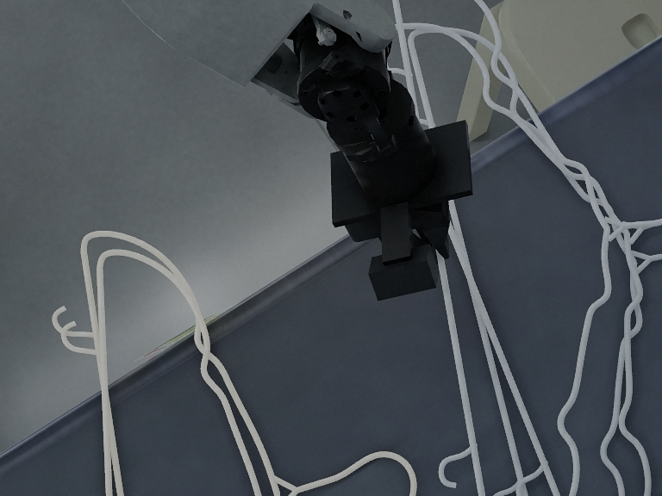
Input: Distance of the cream hanger seen at (265, 461) from the lens? Reply in plain English.
Output: Its depth is about 1.78 m.
Input: What distance separates the white hanger seen at (582, 347) from the camera? Reply in plain English.
Output: Roughly 1.73 m from the viewpoint.
Input: How far is the spot at pixel (390, 22) from me, looking through this camera? Reply in plain English.
Output: The spot at pixel (390, 22) sits about 1.57 m away.
